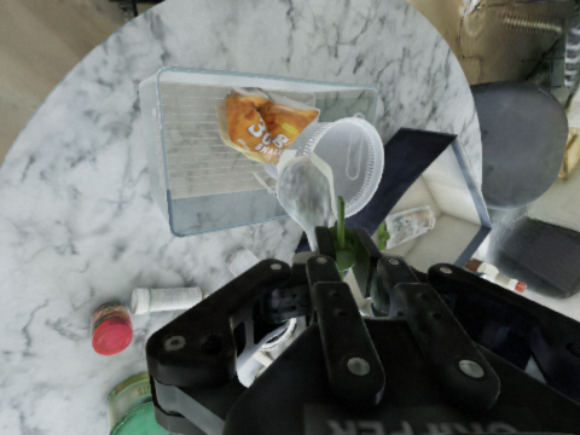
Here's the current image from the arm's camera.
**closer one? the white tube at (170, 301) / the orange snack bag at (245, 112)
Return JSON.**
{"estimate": "orange snack bag"}

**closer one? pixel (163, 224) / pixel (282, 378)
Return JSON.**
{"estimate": "pixel (282, 378)"}

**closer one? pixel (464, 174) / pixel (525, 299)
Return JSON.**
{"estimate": "pixel (525, 299)"}

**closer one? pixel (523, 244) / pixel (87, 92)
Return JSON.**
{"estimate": "pixel (87, 92)"}

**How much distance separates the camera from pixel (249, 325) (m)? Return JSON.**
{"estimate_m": 0.103}

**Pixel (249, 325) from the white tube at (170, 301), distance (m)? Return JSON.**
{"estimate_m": 0.359}

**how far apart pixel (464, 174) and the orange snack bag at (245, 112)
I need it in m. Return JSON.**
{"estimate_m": 0.416}

